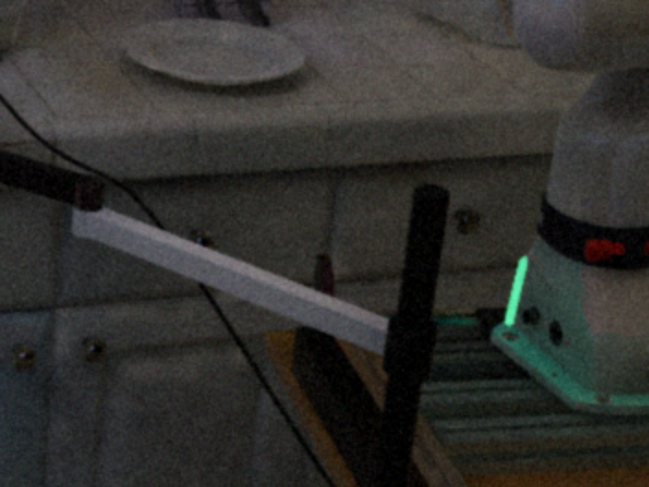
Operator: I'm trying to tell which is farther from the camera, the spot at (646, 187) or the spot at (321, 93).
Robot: the spot at (321, 93)
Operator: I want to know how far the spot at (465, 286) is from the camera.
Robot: 2.41 m
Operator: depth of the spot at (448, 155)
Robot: 2.30 m
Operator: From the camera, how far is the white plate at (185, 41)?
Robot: 2.36 m
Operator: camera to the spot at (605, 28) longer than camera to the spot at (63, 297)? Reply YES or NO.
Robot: NO
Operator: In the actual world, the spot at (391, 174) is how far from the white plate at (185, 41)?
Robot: 0.30 m
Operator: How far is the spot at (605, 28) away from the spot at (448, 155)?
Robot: 0.58 m
